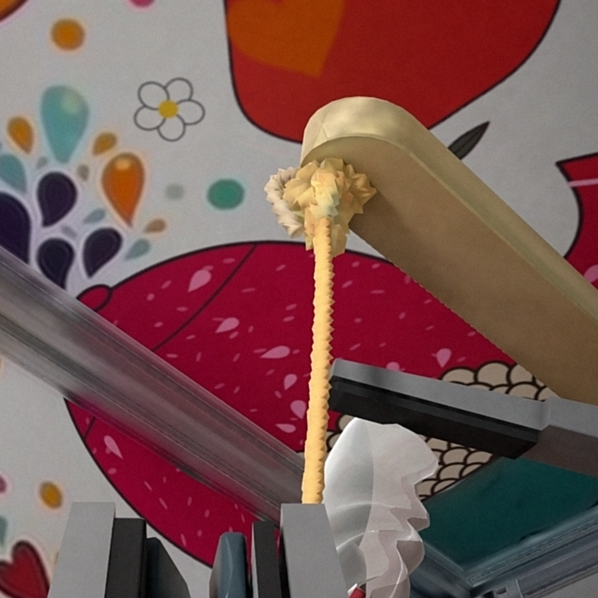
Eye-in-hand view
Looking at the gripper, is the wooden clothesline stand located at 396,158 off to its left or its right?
right
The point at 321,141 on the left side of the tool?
no
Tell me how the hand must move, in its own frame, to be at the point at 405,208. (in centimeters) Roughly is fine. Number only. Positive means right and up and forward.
5, -2, 13
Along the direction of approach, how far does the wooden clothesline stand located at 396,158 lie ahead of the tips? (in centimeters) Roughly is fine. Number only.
12
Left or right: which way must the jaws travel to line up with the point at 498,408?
right
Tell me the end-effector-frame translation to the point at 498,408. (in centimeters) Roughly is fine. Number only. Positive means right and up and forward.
6, -5, 10
